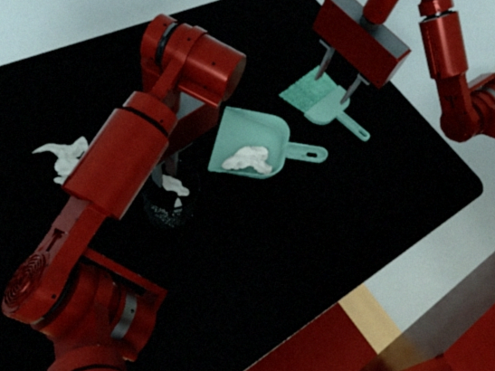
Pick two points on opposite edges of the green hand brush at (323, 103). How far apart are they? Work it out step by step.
True size ≈ 19.4 cm
Edges: (298, 80), (364, 141)
Size in the image = √((364 − 298)² + (141 − 80)²) = 90 px
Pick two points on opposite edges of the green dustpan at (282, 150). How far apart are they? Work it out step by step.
True size ≈ 21.4 cm
Edges: (216, 138), (325, 158)
Size in the image = √((325 − 216)² + (158 − 138)²) = 111 px
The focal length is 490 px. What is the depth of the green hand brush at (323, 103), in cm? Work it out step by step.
Depth = focal length × true size / size in the image = 490 × 19.4 / 90 = 105.6 cm
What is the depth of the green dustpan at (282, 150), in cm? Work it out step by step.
Depth = focal length × true size / size in the image = 490 × 21.4 / 111 = 94.5 cm
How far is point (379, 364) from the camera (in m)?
0.44
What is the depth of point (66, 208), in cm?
44.7
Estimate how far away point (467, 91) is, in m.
0.76
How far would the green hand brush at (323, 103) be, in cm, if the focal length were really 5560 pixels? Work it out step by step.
Depth = focal length × true size / size in the image = 5560 × 19.4 / 90 = 1198.5 cm
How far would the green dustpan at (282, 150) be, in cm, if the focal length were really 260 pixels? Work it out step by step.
Depth = focal length × true size / size in the image = 260 × 21.4 / 111 = 50.1 cm
